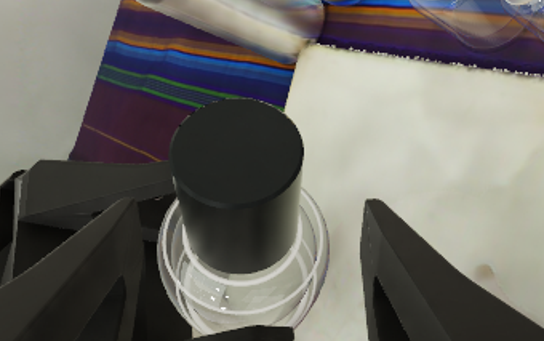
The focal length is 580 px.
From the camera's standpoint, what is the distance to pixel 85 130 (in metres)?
0.652

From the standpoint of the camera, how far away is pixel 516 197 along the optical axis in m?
0.256

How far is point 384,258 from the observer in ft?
0.312

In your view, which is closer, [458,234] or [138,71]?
[458,234]

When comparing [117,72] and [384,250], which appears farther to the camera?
[117,72]

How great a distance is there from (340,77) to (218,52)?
0.157 m

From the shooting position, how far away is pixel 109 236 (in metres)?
0.095

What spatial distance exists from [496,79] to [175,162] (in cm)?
20.4

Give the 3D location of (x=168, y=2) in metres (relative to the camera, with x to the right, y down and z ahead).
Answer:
(-0.059, -0.097, 0.327)

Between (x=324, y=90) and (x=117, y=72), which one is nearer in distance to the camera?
(x=324, y=90)

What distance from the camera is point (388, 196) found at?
30.8 centimetres

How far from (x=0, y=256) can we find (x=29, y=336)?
144 millimetres

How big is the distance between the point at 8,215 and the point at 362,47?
0.745 ft

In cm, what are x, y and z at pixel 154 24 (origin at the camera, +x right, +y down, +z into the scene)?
(-11.9, -14.8, 57.8)

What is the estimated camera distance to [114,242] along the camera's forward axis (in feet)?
0.320

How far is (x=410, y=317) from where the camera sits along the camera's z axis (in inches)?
3.23

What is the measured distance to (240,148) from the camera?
11.9cm
